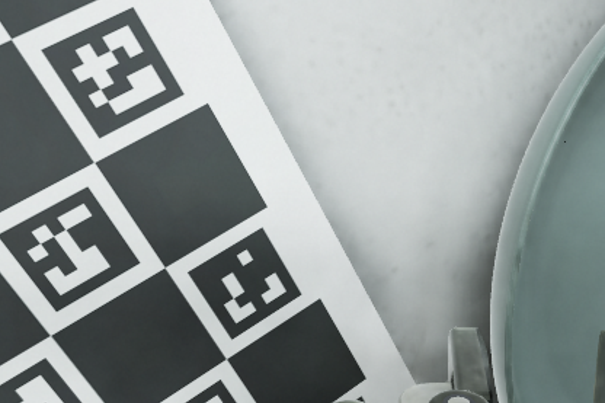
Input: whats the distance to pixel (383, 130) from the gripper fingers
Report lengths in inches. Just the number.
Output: 3.2
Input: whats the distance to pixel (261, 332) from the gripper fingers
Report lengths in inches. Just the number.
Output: 2.9
